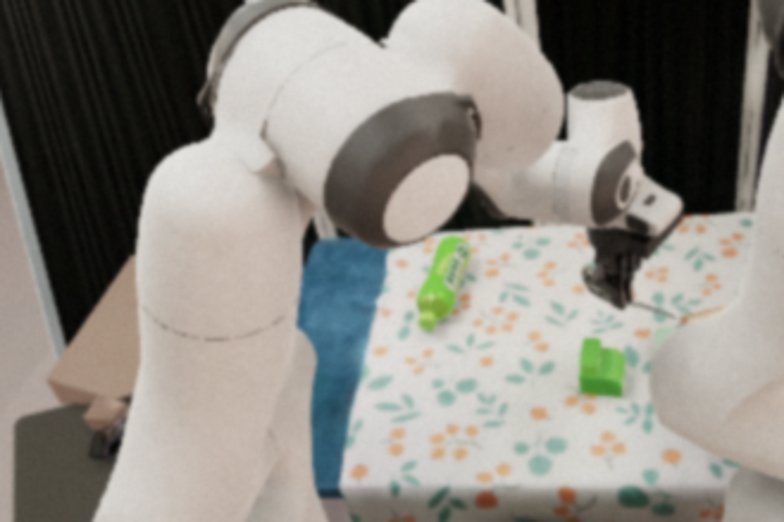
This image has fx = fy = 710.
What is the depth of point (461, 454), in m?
1.003
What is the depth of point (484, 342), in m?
1.181
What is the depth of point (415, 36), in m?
0.499
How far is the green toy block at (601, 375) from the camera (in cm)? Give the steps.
Real size ≈ 7.0 cm
Edge pixels: (599, 395), (604, 348)
Apparent size = sqrt((604 - 599)^2 + (395 - 348)^2) = 47 px
Distance from the camera = focal length * real size / apparent size = 710 * 7.0 / 47 = 105.7 cm
